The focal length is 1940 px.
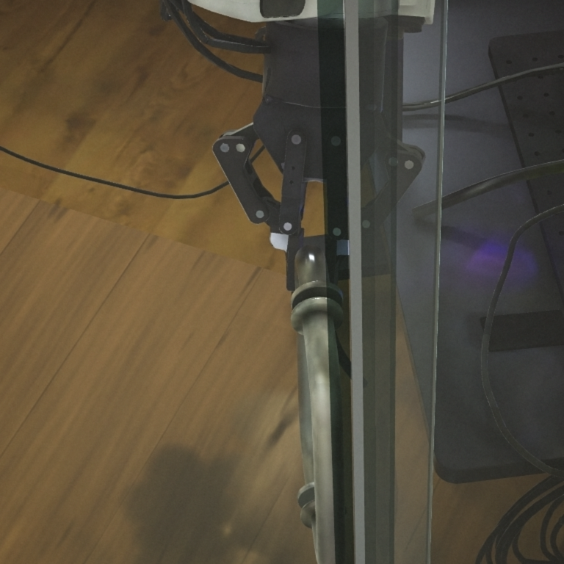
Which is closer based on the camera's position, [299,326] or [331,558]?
[299,326]

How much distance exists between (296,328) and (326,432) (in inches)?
2.57

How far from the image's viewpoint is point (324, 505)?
1200 millimetres

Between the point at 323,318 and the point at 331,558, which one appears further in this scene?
the point at 331,558

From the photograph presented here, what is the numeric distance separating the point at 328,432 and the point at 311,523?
6.92 inches

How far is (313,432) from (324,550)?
118 mm

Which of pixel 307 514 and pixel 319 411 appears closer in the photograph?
pixel 319 411

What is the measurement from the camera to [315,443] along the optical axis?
45.60 inches

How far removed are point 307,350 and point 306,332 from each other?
0.012m

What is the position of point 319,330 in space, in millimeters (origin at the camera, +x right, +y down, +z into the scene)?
(22, 28, 1140)

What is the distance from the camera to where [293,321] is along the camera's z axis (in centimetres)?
115.6

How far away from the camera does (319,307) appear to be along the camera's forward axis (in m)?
1.149

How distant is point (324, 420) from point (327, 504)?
3.29 inches

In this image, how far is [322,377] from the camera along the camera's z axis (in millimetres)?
1129

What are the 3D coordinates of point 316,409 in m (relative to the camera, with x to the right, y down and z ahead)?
(0.020, 0.075, 1.136)

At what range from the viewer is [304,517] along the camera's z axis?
130.5 cm

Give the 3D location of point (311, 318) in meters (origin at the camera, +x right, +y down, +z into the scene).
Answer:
(0.018, 0.021, 1.148)

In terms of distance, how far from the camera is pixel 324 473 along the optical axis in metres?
1.175

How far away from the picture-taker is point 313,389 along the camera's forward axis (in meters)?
1.132

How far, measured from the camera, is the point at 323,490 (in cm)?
118.9

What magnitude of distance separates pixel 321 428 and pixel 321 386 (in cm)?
2.9
